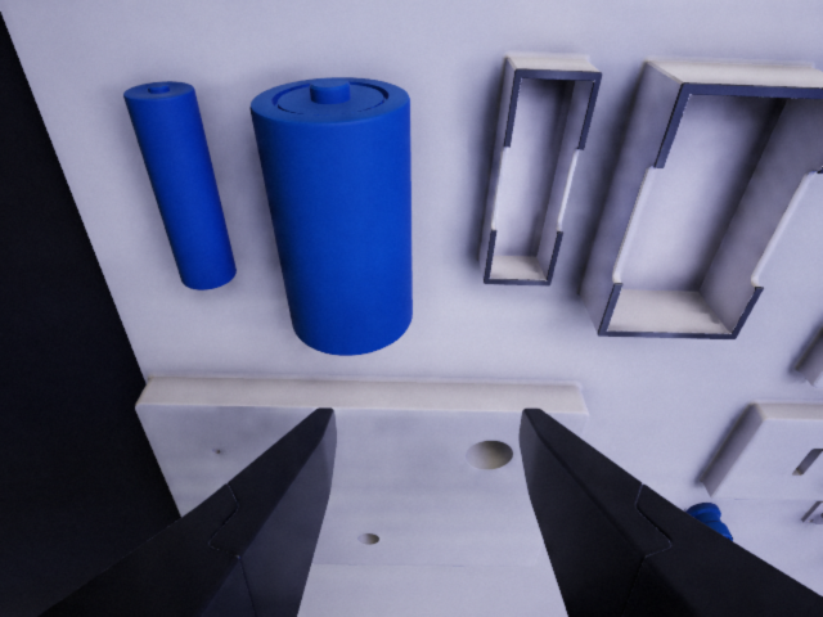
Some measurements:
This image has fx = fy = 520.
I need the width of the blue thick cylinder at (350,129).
3.1 cm
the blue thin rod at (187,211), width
1.4 cm
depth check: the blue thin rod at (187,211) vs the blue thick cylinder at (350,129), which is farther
the blue thin rod
